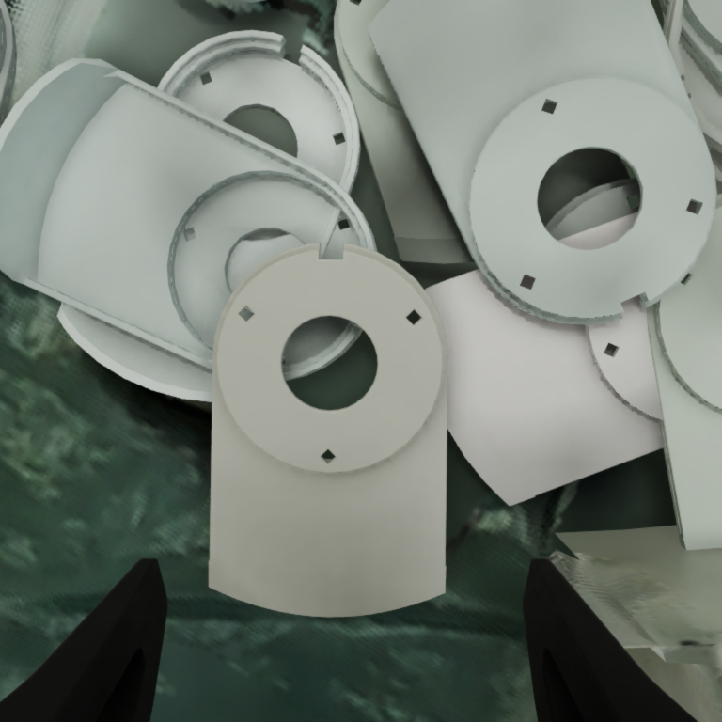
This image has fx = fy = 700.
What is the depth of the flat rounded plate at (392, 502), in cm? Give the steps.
Real size: about 8.6 cm
Opposite edges: (327, 616), (330, 259)
Size in pixels = sqrt((330 - 327)^2 + (616 - 259)^2) = 357 px
Distance = focal length * real size / size in pixels = 700 * 8.6 / 357 = 16.9 cm
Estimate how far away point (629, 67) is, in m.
0.149
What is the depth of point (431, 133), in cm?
15.5
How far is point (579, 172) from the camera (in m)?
0.165
